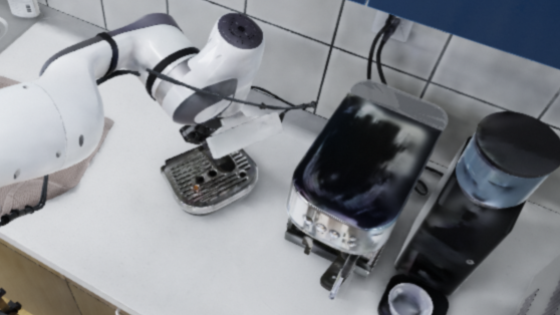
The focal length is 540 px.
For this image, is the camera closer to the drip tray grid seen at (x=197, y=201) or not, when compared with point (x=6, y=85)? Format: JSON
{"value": true}
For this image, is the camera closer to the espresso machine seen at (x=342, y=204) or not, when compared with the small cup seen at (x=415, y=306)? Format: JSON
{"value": true}
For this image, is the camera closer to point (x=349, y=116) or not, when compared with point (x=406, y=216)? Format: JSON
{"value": true}
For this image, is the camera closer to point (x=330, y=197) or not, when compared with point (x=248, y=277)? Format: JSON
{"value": true}
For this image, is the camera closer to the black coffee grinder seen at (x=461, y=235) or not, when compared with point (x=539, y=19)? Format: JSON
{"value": false}
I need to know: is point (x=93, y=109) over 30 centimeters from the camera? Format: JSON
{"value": true}
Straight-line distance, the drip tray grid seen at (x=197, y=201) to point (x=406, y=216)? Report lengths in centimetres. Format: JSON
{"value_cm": 43.8}
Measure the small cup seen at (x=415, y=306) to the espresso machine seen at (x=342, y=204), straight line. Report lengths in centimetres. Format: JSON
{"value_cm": 34.7}
